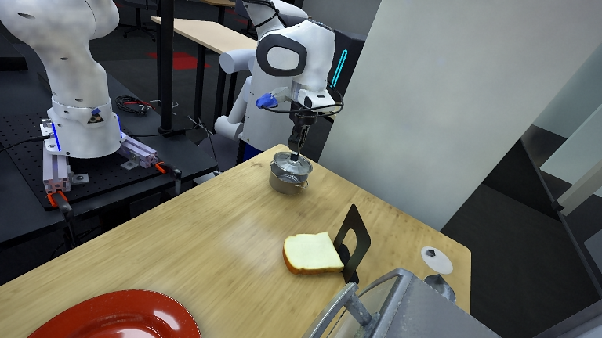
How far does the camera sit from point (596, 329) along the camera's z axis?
56.5 centimetres

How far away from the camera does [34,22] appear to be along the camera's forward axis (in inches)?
18.75

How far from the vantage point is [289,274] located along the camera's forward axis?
596mm

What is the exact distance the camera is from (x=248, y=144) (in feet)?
4.71

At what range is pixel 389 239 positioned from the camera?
774mm

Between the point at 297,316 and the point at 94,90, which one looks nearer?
the point at 297,316

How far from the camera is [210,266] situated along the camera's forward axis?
561mm

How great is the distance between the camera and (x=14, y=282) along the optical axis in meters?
0.45

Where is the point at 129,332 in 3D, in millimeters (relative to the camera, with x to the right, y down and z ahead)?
(-277, 265, 431)

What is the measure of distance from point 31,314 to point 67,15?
1.757ft

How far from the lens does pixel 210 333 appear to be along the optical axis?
461mm

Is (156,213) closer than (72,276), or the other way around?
(72,276)

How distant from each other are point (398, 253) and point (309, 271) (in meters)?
0.29

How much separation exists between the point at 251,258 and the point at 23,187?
59.8cm

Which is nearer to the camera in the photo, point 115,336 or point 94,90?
point 115,336

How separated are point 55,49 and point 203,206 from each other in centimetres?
44.0

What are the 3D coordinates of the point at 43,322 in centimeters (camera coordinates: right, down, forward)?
(-40.0, 23.9, 41.3)
